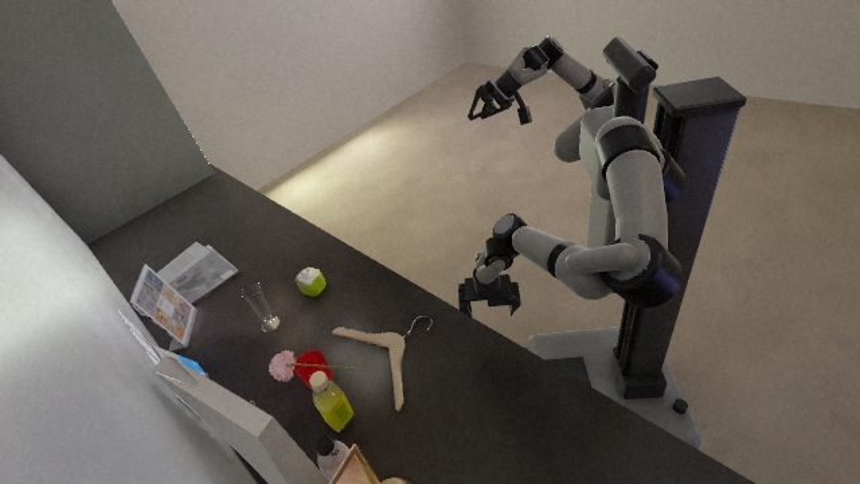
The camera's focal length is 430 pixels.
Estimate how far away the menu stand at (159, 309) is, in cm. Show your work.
Actual span ≈ 21.7 cm
Edge pixels: (134, 287), (190, 336)
Apparent span = sqrt((190 - 134)^2 + (336 - 287)^2) = 74 px
Depth = focal length * actual span / apparent span = 430 * 21.7 / 74 = 126.1 cm
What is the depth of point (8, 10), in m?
1.388
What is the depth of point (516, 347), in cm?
103.4
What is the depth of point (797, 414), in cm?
149.6
